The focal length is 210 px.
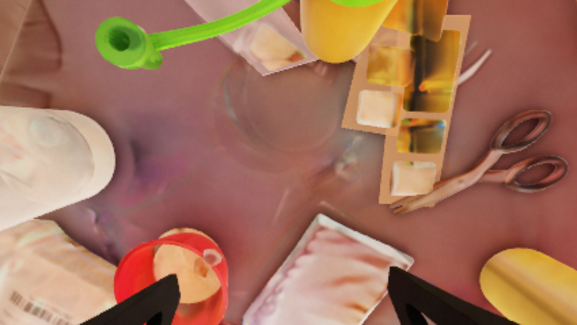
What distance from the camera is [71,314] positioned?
20.4cm

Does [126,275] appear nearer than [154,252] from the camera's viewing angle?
Yes

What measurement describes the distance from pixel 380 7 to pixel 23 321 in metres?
0.406

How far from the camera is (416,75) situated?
0.603 feet

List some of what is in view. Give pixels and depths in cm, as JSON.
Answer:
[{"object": "flat tan packaging", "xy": [426, 118], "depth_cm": 19.3}, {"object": "scissors", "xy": [452, 182], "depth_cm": 19.9}]

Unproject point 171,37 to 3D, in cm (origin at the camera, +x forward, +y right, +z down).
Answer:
(8.2, -4.6, -4.9)

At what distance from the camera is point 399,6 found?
0.175 metres

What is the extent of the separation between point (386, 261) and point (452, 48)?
0.652 feet

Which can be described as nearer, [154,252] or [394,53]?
[394,53]

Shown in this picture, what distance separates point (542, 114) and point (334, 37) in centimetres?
19.4

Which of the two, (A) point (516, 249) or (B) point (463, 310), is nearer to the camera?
(B) point (463, 310)

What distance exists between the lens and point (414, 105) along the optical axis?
188 millimetres

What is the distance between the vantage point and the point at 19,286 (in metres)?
0.199

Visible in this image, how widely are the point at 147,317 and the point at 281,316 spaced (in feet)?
0.617

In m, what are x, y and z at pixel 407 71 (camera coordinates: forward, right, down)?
(0.184, 0.102, -0.077)

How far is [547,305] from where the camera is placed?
0.157m

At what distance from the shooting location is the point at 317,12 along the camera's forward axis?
126 millimetres

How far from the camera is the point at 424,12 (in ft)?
0.573
